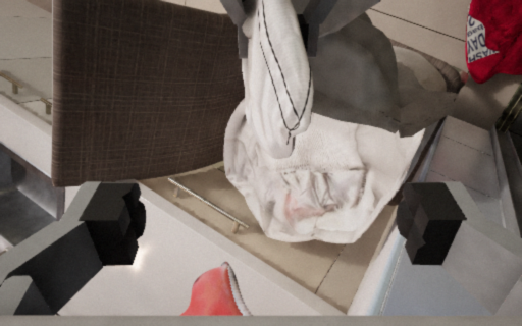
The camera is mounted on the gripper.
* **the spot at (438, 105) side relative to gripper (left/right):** right
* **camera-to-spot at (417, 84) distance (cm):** 40
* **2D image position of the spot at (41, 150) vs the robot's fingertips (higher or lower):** higher
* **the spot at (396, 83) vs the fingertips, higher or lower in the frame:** higher
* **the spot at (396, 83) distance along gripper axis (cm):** 21
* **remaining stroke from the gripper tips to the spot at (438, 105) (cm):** 21
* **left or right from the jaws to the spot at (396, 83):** right
